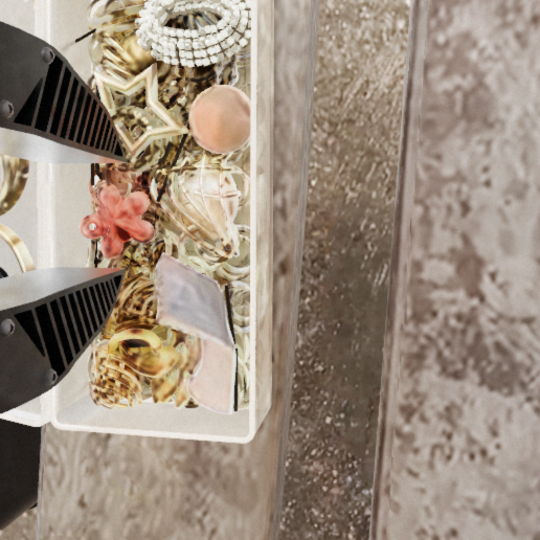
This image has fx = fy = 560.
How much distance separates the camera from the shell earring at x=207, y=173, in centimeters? Somewhere near 19.4 centimeters.
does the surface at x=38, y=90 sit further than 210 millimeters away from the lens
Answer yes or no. No.
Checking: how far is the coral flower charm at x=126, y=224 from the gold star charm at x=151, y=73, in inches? About 2.0 inches apart.
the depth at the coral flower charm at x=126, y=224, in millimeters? Estimated at 192 millimeters.
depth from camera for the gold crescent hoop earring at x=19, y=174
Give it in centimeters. Maybe 19.4 centimeters.
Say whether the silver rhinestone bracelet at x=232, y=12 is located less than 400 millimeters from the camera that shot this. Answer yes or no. Yes.
